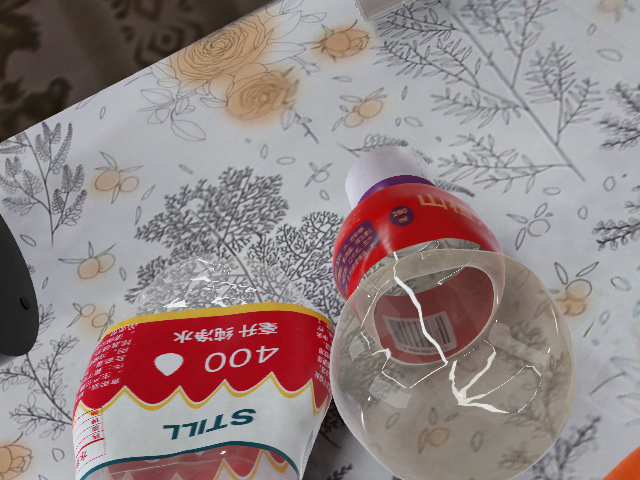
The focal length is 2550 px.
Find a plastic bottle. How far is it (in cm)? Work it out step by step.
Position in the image: (432, 399)
Endpoints: (335, 331), (569, 331)
Span in pixels = 569 - 335 = 234 px
Physical span: about 7.2 cm
Depth = focal length * physical span / span in pixels = 2550 * 7.2 / 234 = 78.5 cm
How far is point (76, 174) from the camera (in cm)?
99.9
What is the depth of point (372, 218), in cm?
83.2
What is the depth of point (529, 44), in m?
0.96
